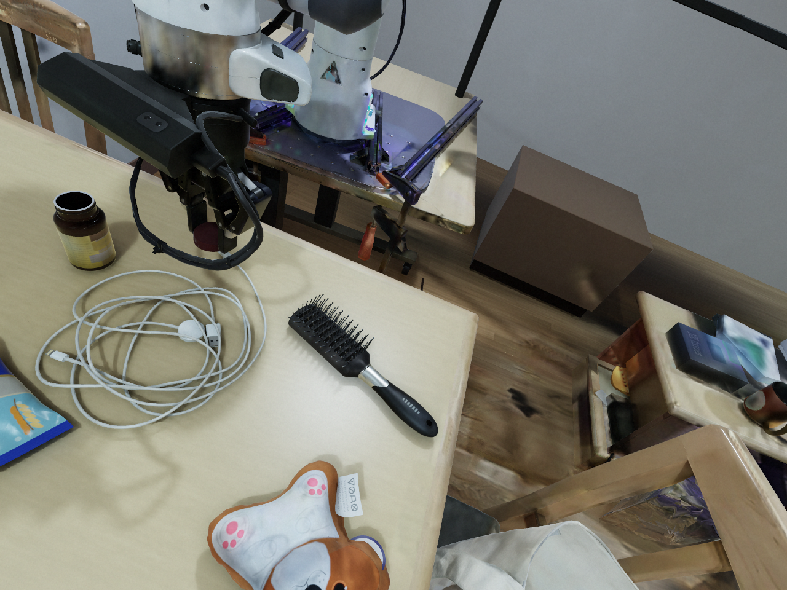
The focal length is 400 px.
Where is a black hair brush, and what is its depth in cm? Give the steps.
Position in the image: (328, 347)
Endpoints: (302, 304), (438, 431)
Span in the image = sqrt((438 - 302)^2 + (431 - 304)^2) = 186 px
True span ≈ 22.2 cm
Depth = focal length * true span / span in the image = 400 * 22.2 / 186 = 47.7 cm
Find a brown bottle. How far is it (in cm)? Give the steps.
Position in the image: (91, 253)
Endpoints: (70, 191), (96, 270)
Span in the image = sqrt((96 - 70)^2 + (270 - 191)^2) = 83 px
True span ≈ 9.2 cm
Depth = focal length * true span / span in the image = 400 * 9.2 / 83 = 44.3 cm
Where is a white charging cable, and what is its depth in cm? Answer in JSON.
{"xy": [186, 400], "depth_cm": 39.3}
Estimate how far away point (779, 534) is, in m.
0.379
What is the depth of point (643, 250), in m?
1.621
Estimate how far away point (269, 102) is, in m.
0.860
